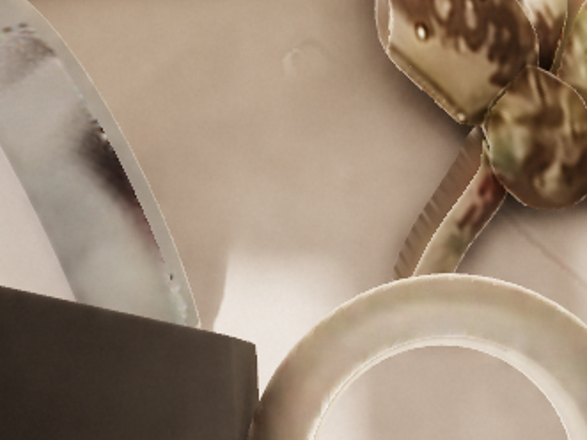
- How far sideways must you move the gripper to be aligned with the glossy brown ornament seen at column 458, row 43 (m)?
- Taken left-right from the claw, the glossy brown ornament seen at column 458, row 43 is located 0.014 metres to the right.
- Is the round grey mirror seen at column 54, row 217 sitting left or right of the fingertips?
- Measured against the claw, the round grey mirror seen at column 54, row 217 lies left.
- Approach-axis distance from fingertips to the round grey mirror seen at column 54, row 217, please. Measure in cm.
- The forward distance from the fingertips along the gripper's pointing direction to the round grey mirror seen at column 54, row 217 is 3.9 centimetres.
